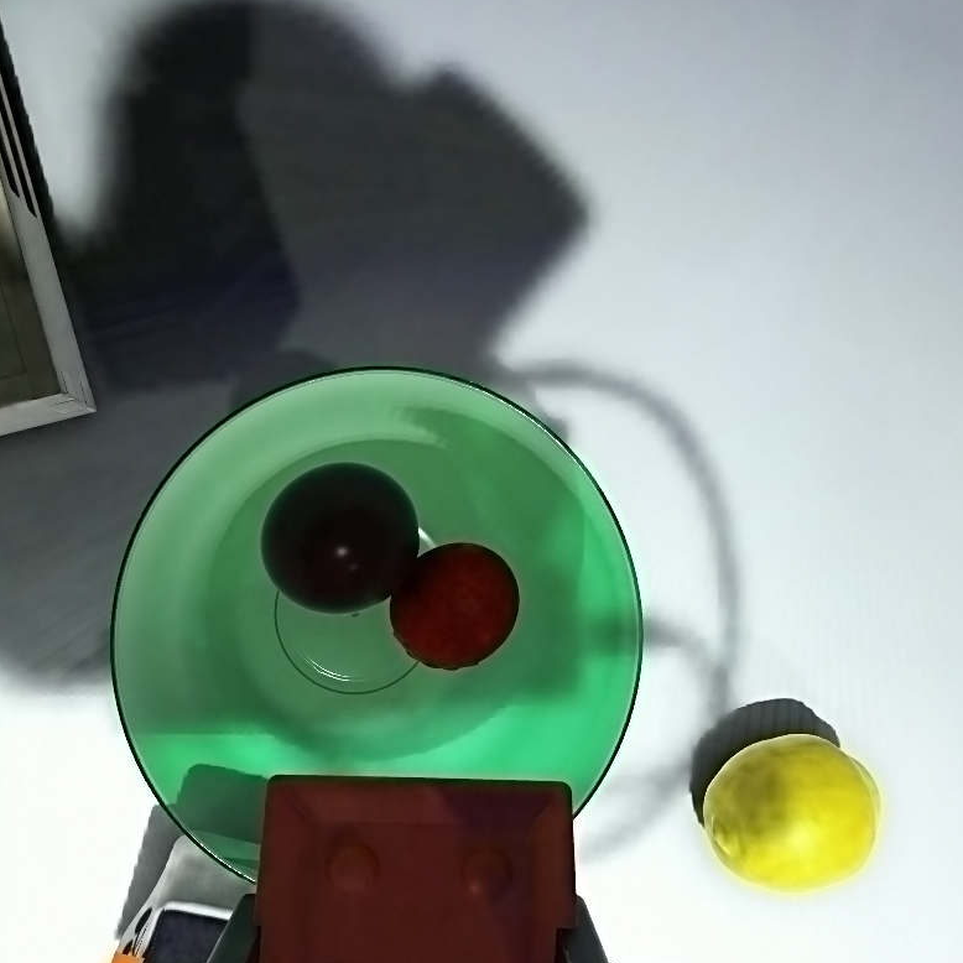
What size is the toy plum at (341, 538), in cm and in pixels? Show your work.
Physical size ≈ 5.1 cm
Endpoints: (259, 538), (419, 538)
Size in the image = 419 − 259 = 160 px
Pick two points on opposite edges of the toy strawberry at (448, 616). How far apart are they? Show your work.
Physical size ≈ 4.5 cm
Endpoints: (419, 660), (493, 551)
Size in the image = √((493 − 419)² + (660 − 551)²) = 132 px
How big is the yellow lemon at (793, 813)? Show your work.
Physical size ≈ 6.1 cm
Endpoints: (708, 835), (878, 793)
Size in the image = √((878 − 708)² + (835 − 793)²) = 175 px
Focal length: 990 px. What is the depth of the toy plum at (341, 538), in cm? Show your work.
Depth = focal length × physical size ÷ size in the image = 990 × 5.1 ÷ 160 = 31.6 cm
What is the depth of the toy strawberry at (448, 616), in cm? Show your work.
Depth = focal length × physical size ÷ size in the image = 990 × 4.5 ÷ 132 = 33.8 cm
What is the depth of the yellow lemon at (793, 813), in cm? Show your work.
Depth = focal length × physical size ÷ size in the image = 990 × 6.1 ÷ 175 = 34.5 cm
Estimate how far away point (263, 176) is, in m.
0.358
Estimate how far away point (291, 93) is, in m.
0.360
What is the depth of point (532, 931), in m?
0.167
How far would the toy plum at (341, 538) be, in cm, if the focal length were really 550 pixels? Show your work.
Depth = focal length × physical size ÷ size in the image = 550 × 5.1 ÷ 160 = 17.5 cm
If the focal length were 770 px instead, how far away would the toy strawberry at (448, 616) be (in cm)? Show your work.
Depth = focal length × physical size ÷ size in the image = 770 × 4.5 ÷ 132 = 26.2 cm
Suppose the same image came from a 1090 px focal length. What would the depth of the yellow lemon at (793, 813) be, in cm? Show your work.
Depth = focal length × physical size ÷ size in the image = 1090 × 6.1 ÷ 175 = 38.0 cm
